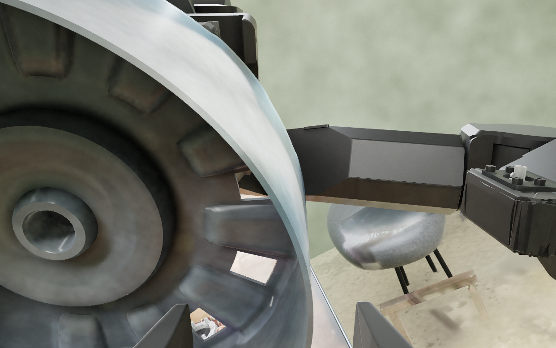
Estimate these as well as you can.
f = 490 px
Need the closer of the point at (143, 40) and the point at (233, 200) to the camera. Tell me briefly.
The point at (143, 40) is in front.
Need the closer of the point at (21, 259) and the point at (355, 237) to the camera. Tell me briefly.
The point at (21, 259) is in front.
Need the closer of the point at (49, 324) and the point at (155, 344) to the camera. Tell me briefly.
The point at (155, 344) is in front.
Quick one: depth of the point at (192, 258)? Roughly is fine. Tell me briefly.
About 15 centimetres.
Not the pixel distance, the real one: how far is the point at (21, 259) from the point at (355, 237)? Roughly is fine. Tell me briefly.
Best guess: 196 centimetres.
